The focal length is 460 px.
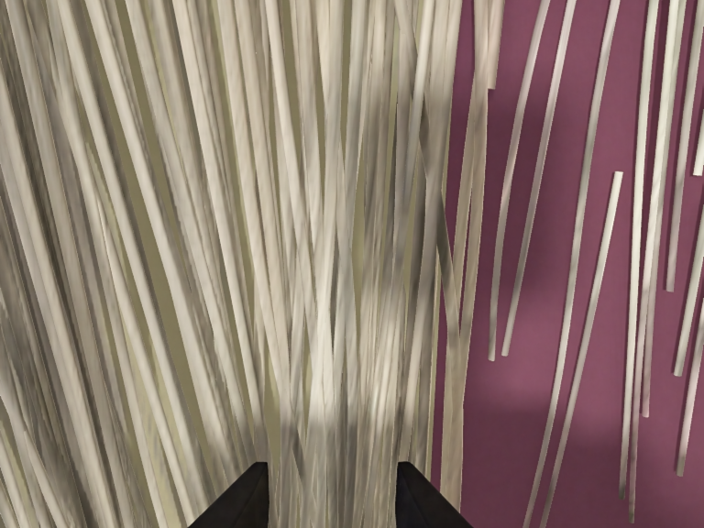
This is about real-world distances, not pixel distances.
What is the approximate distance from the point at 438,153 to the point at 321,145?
0.024 m

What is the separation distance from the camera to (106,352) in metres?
0.101

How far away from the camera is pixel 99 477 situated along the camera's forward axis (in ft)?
0.334

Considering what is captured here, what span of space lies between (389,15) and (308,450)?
0.095 m

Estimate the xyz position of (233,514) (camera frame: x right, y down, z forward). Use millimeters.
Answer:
(-20, 42, 77)

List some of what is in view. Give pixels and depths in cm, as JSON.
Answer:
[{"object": "long thin stick", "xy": [428, 5], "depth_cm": 8.1}, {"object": "loose thin sticks", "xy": [582, 189], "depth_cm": 9.8}]

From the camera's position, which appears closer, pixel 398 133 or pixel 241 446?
pixel 398 133

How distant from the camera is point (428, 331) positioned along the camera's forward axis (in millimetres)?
102

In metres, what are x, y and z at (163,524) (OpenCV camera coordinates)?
(-0.044, 0.061, 0.109)

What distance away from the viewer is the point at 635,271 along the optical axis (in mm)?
102

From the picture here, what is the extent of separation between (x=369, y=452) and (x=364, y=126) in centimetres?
7.9

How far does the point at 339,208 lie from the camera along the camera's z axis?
9.2 centimetres

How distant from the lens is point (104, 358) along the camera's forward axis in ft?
0.334

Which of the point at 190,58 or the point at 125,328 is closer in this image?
the point at 190,58

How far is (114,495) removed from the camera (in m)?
0.111

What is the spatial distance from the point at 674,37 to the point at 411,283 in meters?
0.069

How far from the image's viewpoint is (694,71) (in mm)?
90
